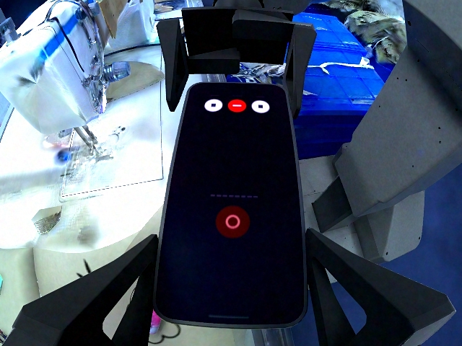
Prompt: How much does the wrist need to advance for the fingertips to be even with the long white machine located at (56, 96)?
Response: 0.115 metres

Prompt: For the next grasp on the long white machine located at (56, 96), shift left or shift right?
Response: left

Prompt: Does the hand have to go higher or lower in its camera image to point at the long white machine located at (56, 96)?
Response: up

